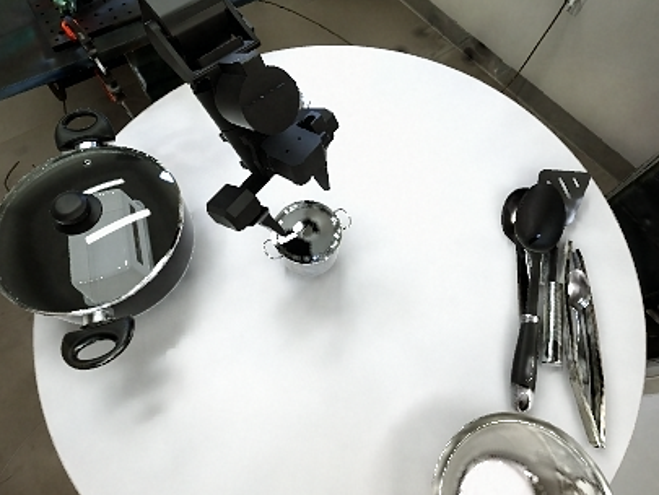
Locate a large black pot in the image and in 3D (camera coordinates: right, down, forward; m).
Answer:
(116, 326), at (-0.250, 0.092, 0.485)

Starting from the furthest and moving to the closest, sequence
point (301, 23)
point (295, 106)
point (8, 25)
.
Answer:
point (301, 23) → point (8, 25) → point (295, 106)

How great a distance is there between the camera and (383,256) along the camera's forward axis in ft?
2.110

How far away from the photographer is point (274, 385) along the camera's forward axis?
0.565m

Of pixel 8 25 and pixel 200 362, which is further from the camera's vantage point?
pixel 8 25

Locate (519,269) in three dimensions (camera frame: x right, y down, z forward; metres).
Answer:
(0.290, 0.033, 0.634)

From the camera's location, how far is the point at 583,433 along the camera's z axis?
551 millimetres

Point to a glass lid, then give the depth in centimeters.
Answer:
(69, 241), 50.1 centimeters

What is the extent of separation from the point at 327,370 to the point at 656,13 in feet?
4.625

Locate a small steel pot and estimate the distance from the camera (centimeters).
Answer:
[311,271], 60.3 centimeters

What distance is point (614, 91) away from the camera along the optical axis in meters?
1.401

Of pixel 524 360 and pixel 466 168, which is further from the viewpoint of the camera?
pixel 466 168

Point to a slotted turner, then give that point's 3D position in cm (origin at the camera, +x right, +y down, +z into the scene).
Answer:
(554, 315), at (31.5, 9.4, 58.7)

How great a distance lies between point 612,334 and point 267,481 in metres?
0.516

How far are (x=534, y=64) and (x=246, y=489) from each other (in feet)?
5.657

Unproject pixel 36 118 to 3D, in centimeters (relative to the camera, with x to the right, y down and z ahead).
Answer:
(-118.3, -52.3, 162.9)

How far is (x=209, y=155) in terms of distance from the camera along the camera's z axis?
28.02 inches

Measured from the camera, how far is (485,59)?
175.7 centimetres

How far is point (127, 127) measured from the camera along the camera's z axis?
2.402 ft

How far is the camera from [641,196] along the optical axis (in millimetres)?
830

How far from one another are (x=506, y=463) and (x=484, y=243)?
11.97 inches
